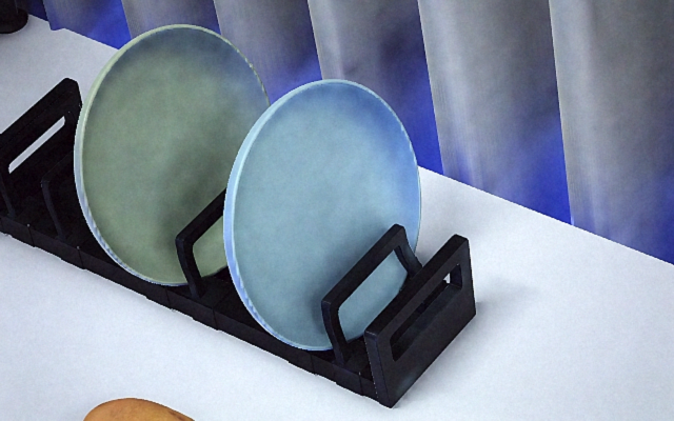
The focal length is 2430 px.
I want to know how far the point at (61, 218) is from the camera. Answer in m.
Looks like 1.88 metres.

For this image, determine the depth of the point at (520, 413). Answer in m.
Looks like 1.72 metres.

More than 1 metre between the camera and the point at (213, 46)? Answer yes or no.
yes

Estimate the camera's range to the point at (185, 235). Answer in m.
That's 1.79 metres.

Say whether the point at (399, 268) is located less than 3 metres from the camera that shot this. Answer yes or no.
yes

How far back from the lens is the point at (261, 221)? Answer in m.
Around 1.72 metres.

